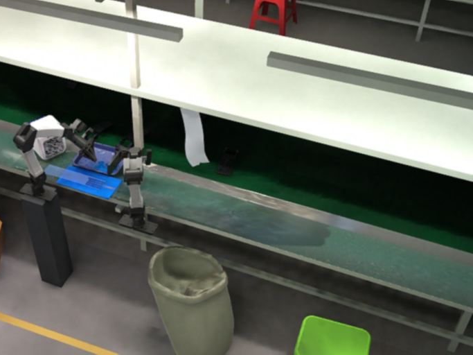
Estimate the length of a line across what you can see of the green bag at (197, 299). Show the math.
Physical size ≈ 38.9 cm
Endpoints: (157, 306), (229, 295)
Size in pixels = √((229 − 157)² + (306 − 295)²) = 73 px
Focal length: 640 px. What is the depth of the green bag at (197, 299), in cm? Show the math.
Distance = focal length × physical size ÷ size in pixels = 640 × 38.9 ÷ 73 = 341.0 cm
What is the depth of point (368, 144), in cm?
301.7
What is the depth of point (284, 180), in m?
3.613
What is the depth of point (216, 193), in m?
3.503
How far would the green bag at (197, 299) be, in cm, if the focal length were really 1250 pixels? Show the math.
Distance = focal length × physical size ÷ size in pixels = 1250 × 38.9 ÷ 73 = 666.1 cm
